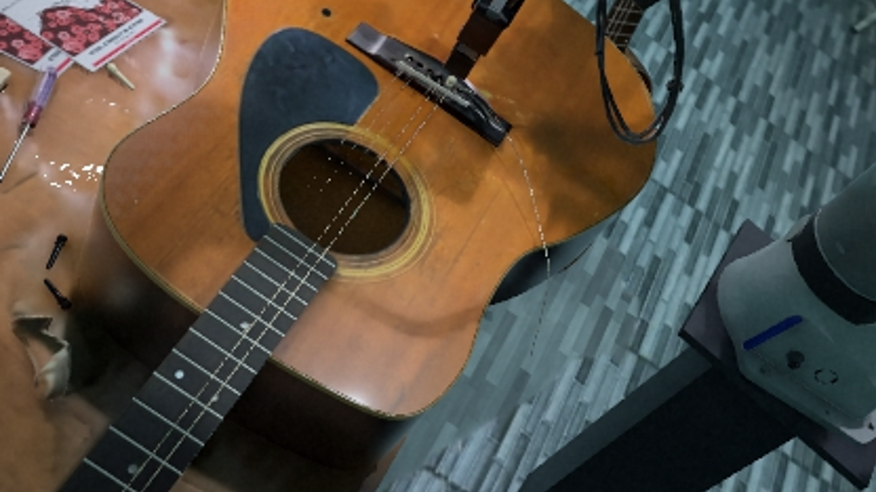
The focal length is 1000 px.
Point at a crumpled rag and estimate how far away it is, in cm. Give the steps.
Position in the image: (49, 371)
Opposite edges: (31, 361), (70, 347)
Size in the image = sqrt((70 - 31)^2 + (361 - 347)^2) = 41 px
Physical size: about 2.9 cm
Distance = focal length * physical size / size in the image = 1000 * 2.9 / 41 = 70.7 cm
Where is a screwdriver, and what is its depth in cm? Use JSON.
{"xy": [30, 123], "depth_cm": 78.6}
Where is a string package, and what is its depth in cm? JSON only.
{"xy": [91, 26], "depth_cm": 87.5}
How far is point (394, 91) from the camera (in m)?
0.845
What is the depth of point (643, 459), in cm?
119.0
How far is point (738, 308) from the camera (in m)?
1.008
